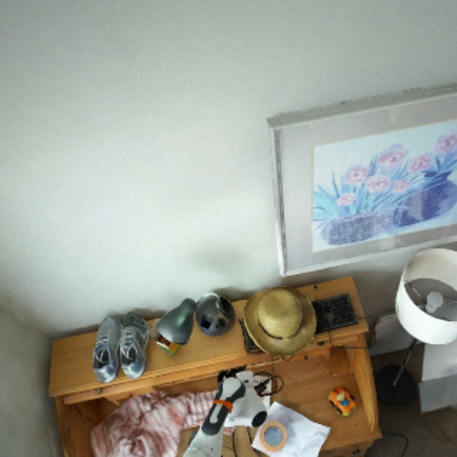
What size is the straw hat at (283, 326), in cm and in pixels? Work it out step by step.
Actual size ≈ 28.8 cm
Edge pixels: (267, 288), (294, 353)
Apparent size = √((294 - 267)² + (353 - 288)²) = 70 px
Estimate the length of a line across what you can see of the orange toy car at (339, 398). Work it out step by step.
Actual size ≈ 12.4 cm
Edge pixels: (331, 390), (352, 411)
Apparent size = √((352 - 331)² + (411 - 390)²) = 30 px
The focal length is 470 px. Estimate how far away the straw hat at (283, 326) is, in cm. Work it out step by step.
Depth = focal length × actual size / apparent size = 470 × 28.8 / 70 = 193.4 cm
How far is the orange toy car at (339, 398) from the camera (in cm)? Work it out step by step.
Depth = focal length × actual size / apparent size = 470 × 12.4 / 30 = 194.3 cm
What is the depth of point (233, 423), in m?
1.674
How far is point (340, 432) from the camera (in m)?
2.033
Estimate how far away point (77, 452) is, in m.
1.869
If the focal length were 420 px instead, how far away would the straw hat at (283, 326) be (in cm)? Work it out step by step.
Depth = focal length × actual size / apparent size = 420 × 28.8 / 70 = 172.8 cm
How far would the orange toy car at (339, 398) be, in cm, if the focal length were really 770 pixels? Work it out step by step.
Depth = focal length × actual size / apparent size = 770 × 12.4 / 30 = 318.3 cm
